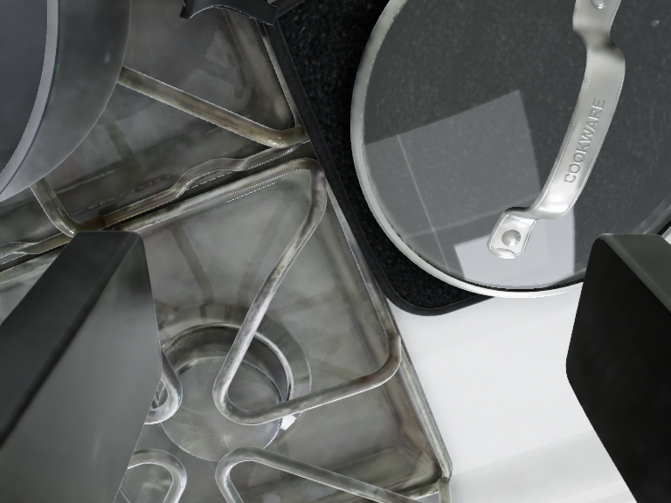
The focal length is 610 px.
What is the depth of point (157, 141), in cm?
29.8
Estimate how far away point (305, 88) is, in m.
0.261
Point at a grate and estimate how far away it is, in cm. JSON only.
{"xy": [444, 481], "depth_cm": 35.2}
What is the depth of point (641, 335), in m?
0.061
